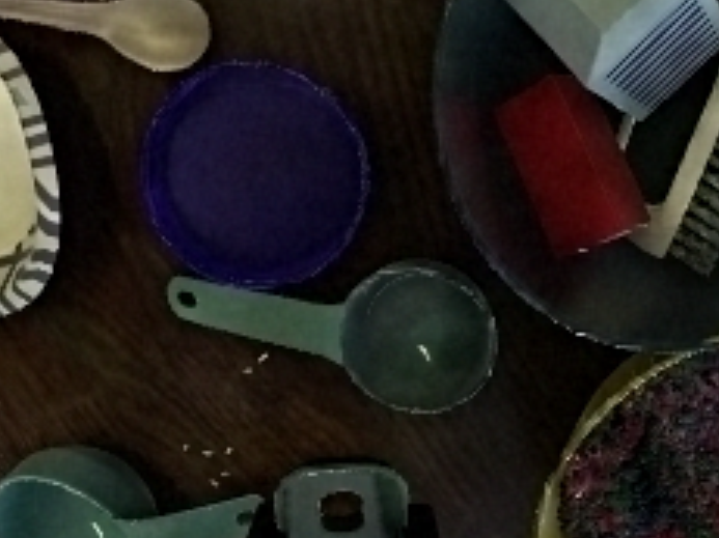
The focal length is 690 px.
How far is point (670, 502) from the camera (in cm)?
28.1
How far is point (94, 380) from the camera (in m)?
0.326
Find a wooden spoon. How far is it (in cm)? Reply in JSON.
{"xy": [157, 32], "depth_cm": 26.8}
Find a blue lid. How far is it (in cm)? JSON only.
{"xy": [244, 191], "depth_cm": 28.6}
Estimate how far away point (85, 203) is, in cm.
29.7
